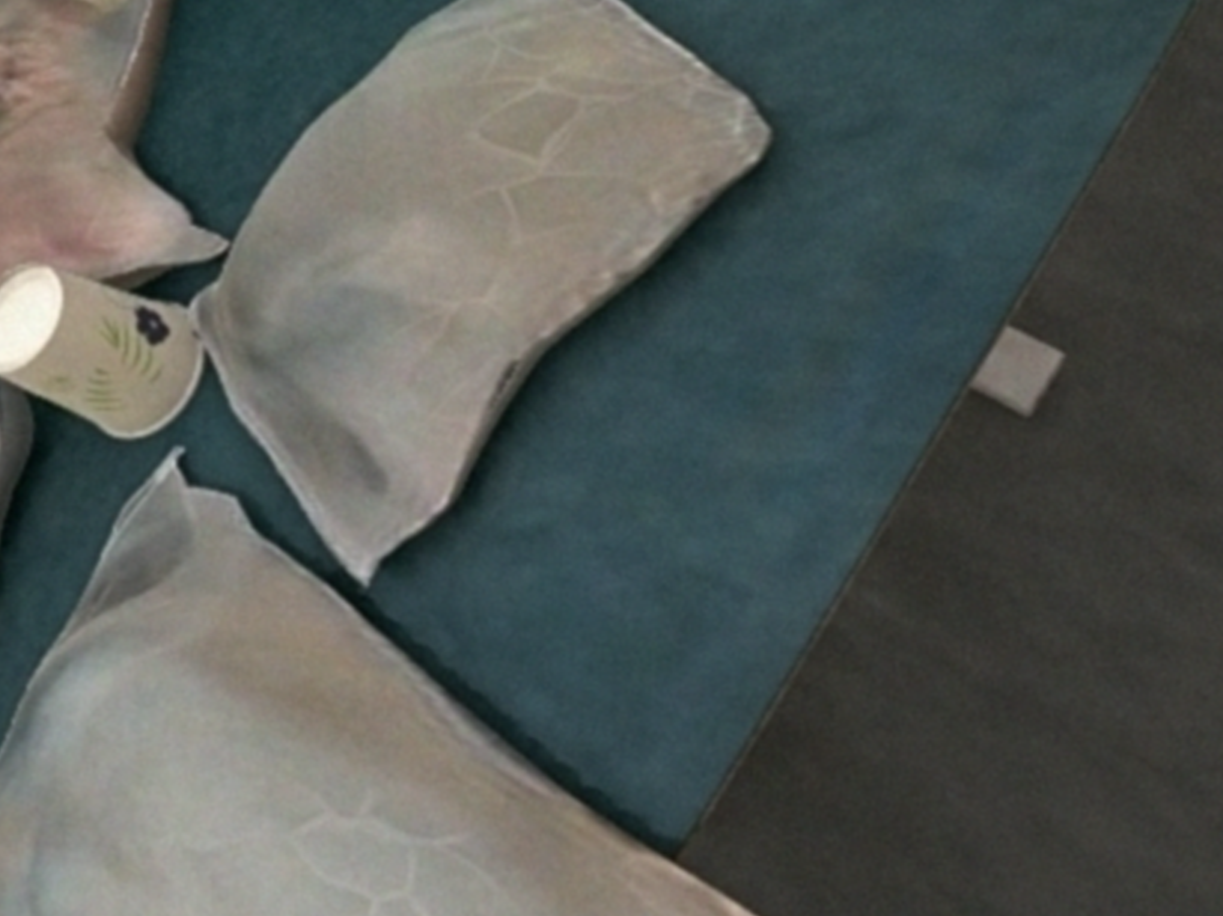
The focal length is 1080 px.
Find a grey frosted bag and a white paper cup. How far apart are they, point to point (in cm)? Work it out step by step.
Grey frosted bag: at (364, 388), depth ≈ 46.9 cm
White paper cup: at (135, 379), depth ≈ 51.5 cm
Offset in the image plane ≈ 12.0 cm
Depth offset = 51.5 - 46.9 = 4.6 cm
Total distance = √(offset in the image plane² + depth offset²) = √(12.0² + 4.6²) = 12.9 cm
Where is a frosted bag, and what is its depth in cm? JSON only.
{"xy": [28, 141], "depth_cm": 59.5}
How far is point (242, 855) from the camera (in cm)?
39.5
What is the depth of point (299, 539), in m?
0.49
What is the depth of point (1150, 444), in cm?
105.1
